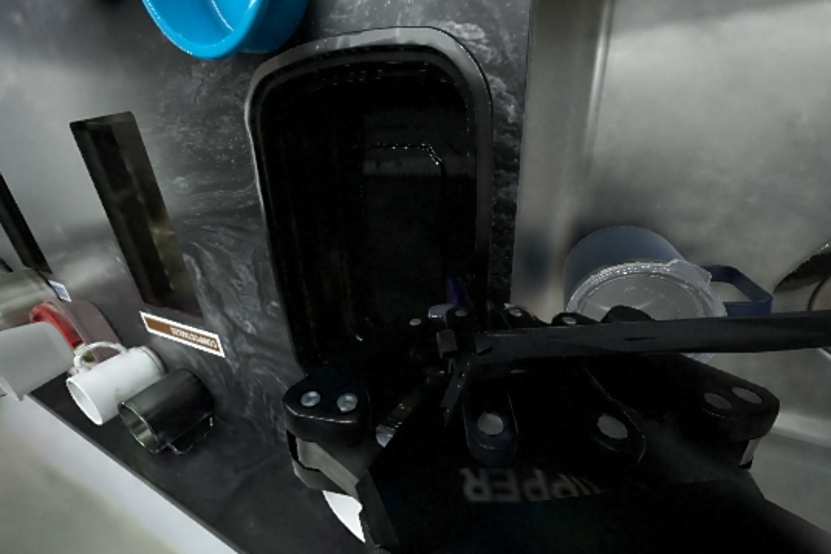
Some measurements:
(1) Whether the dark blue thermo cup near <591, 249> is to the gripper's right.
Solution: Yes
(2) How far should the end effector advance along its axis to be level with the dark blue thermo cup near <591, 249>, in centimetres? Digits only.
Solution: 8.9
